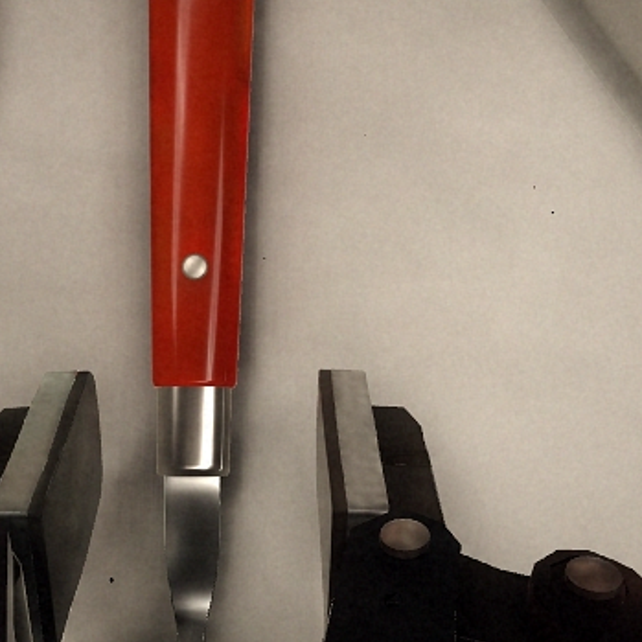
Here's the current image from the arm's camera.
tool tip to the spoon at pixel [199, 363] along axis - 0.016 m
the spot at pixel [146, 208] offset from the gripper tips along pointing direction - 0.040 m
planar gripper move to the spot at pixel [482, 76] - right by 0.047 m; up by 0.041 m
Vertical end effector aim correction toward the spot at pixel [146, 208] (wrist cam) - up
side offset from the jaws to the spoon at pixel [199, 363] - left by 0.002 m
